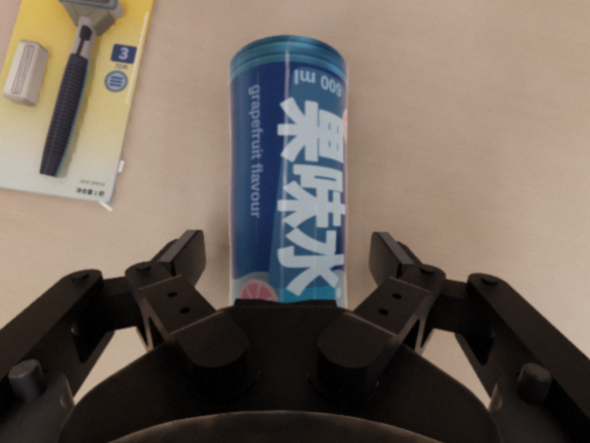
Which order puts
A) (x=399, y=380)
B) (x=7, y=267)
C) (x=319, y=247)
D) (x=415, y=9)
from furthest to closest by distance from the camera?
(x=415, y=9)
(x=7, y=267)
(x=319, y=247)
(x=399, y=380)

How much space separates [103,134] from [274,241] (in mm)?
151

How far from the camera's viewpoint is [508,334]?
7.6 centimetres

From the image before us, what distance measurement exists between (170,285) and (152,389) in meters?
0.03

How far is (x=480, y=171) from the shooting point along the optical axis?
0.641ft

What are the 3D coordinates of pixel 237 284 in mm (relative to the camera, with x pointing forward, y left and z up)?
(137, 27, -30)

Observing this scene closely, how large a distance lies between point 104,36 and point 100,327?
20.5 cm

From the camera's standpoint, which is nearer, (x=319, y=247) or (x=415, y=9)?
(x=319, y=247)

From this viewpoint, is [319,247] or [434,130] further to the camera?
[434,130]

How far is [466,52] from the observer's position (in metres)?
0.20

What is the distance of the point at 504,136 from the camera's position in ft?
0.65

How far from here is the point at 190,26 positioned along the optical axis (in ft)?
0.67

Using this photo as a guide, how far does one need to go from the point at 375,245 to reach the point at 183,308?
3.76 inches

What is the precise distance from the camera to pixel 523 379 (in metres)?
0.06

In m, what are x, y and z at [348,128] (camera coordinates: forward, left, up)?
(0.197, -0.037, 0.064)

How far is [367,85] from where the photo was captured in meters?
0.20

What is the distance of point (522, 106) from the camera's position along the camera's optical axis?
200mm

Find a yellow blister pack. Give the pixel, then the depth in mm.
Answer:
[29, 148], 190 mm
